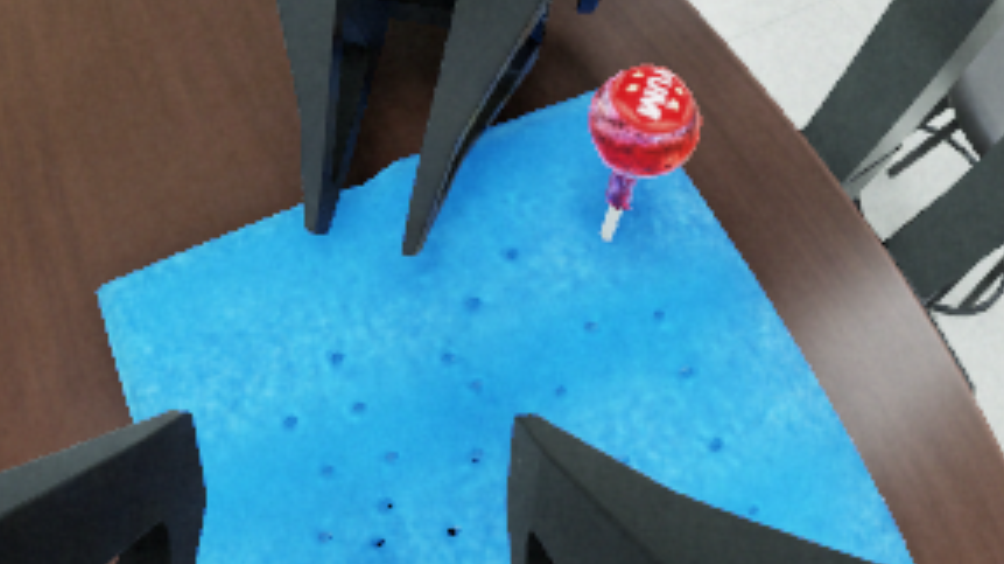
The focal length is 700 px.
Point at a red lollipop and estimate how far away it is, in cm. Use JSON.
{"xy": [662, 134], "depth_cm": 14.1}
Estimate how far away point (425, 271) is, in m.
0.196
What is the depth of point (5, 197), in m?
0.232
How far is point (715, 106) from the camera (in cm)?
24.1
